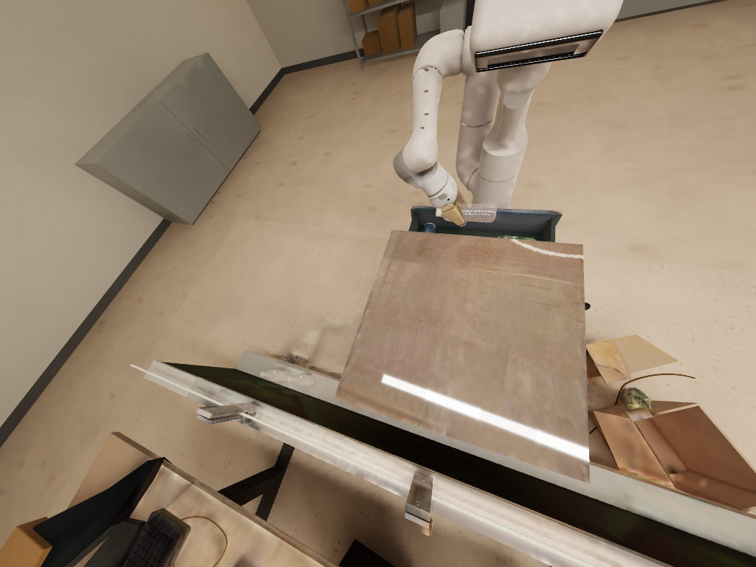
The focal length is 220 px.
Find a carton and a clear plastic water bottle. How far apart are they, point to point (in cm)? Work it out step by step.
Carton: pixel (619, 360), depth ≈ 93.3 cm
Clear plastic water bottle: pixel (481, 209), depth ≈ 72.1 cm
Gap across the image ≈ 88.3 cm
Depth gap = 93.3 - 72.1 = 21.2 cm
Total distance = √(gap across the image² + depth gap²) = √(88.3² + 21.2²) = 90.8 cm
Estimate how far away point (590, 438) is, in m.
1.046
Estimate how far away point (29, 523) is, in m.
0.811
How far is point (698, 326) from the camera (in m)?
1.103
